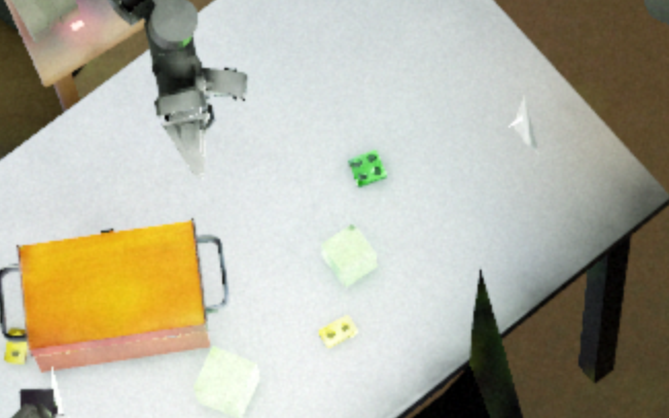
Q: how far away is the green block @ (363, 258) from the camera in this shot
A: The camera is separated from the green block @ (363, 258) by 369 centimetres.
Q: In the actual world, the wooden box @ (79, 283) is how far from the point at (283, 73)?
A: A string stretched from the wooden box @ (79, 283) to the point at (283, 73) would measure 41 centimetres.
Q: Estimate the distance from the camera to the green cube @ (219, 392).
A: From the lens, the green cube @ (219, 392) is about 363 centimetres away.
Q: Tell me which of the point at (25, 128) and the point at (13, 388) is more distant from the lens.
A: Of the two, the point at (25, 128) and the point at (13, 388), the farther is the point at (25, 128).
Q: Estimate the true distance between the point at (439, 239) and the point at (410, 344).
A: The point at (410, 344) lies at a distance from the point at (439, 239) of about 15 centimetres.
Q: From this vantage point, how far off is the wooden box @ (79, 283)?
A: The depth of the wooden box @ (79, 283) is 365 centimetres.
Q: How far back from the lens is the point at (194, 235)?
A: Along the camera's viewing axis, the point at (194, 235) is 366 centimetres out.
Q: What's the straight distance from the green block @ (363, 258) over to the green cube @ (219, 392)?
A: From the green block @ (363, 258) to the green cube @ (219, 392) it is 25 centimetres.
